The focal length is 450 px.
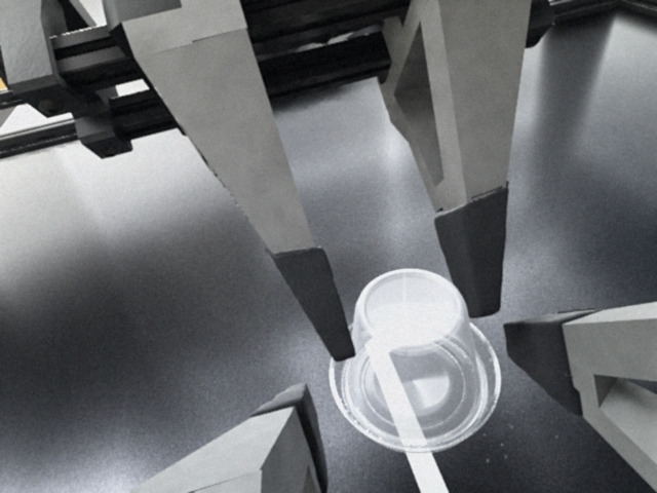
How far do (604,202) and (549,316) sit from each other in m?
0.20

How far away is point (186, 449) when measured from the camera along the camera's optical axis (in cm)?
20.0

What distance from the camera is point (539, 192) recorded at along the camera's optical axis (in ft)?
0.96

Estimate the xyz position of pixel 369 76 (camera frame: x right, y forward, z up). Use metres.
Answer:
(0.013, 0.147, 0.056)

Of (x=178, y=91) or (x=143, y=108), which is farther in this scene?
(x=143, y=108)

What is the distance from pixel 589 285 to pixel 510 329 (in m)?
0.13

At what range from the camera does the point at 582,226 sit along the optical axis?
0.863ft

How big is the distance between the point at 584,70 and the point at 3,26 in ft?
1.48

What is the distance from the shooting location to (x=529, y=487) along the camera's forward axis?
0.17 meters

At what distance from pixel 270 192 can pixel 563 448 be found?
15.8cm

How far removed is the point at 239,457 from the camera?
0.06 metres

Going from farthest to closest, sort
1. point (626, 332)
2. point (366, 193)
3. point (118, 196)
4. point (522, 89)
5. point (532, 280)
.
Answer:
point (522, 89) > point (118, 196) > point (366, 193) > point (532, 280) > point (626, 332)

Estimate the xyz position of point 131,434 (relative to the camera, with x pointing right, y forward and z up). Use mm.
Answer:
(-92, 209, -88)

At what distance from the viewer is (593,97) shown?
37.2 cm

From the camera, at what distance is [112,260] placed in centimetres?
31.2

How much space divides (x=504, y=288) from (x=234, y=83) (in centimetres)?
19.2

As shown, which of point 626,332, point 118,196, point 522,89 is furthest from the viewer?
point 522,89

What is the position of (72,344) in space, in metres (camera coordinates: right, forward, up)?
(-0.148, 0.258, -0.057)

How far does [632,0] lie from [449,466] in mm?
567

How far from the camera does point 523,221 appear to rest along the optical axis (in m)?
0.27

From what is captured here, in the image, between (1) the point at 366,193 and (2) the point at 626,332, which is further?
(1) the point at 366,193

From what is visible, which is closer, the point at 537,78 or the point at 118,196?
the point at 118,196

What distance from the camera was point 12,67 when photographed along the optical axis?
0.328 feet
